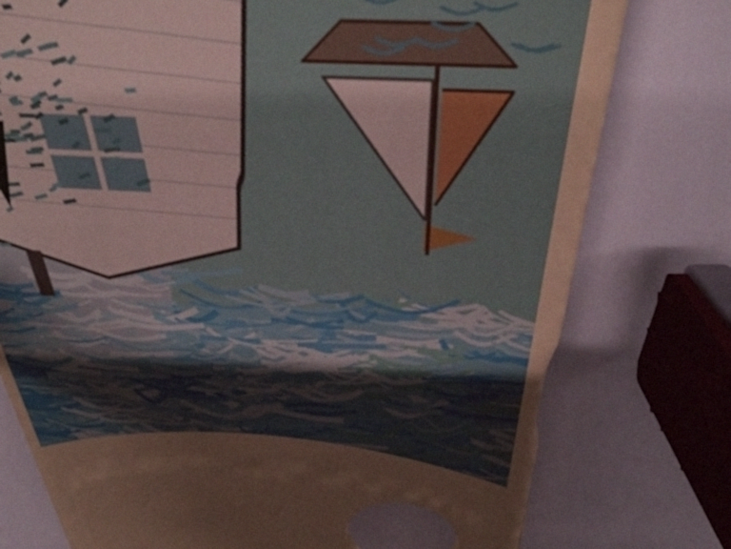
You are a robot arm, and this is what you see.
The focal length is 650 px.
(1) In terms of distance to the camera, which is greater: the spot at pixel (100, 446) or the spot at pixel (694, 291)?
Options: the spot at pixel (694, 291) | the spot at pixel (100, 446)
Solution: the spot at pixel (100, 446)
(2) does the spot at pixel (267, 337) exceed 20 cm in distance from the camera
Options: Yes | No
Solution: No
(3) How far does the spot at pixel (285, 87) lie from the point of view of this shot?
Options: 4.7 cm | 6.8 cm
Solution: 6.8 cm
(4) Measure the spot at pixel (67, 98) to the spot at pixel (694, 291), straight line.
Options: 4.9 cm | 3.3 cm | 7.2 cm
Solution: 7.2 cm
